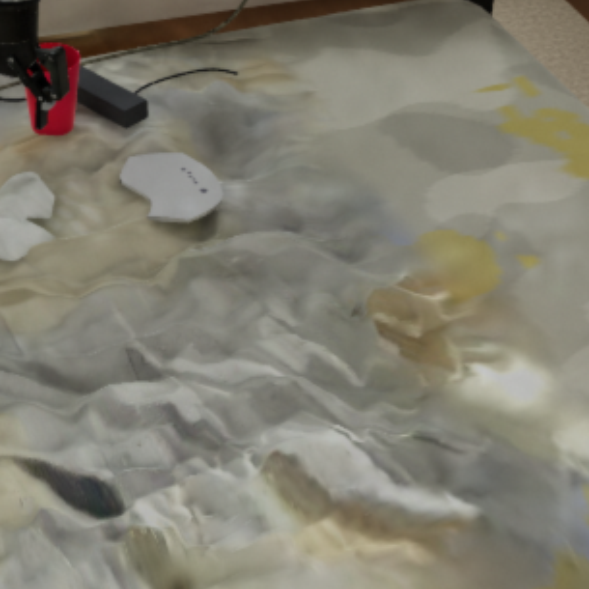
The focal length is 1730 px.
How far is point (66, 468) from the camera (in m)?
1.771
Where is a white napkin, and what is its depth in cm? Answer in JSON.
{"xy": [26, 196], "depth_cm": 212.6}
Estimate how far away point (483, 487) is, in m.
1.755
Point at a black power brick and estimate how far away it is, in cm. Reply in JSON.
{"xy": [95, 97], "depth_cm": 229.8}
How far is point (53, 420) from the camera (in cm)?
183.4
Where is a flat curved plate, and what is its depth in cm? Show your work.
Pixel: (182, 190)
Edge pixels: (126, 187), (219, 187)
Span in the image = 219 - 126 = 93 px
Physical span ≈ 11.9 cm
Depth = focal length · physical span / span in the image = 1730 · 11.9 / 93 = 221.4 cm
